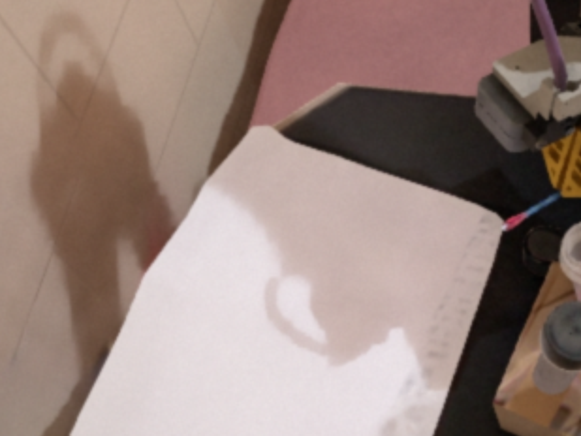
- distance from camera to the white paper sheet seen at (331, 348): 662 millimeters.
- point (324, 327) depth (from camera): 671 millimeters.
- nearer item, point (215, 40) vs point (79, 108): Point (79, 108).
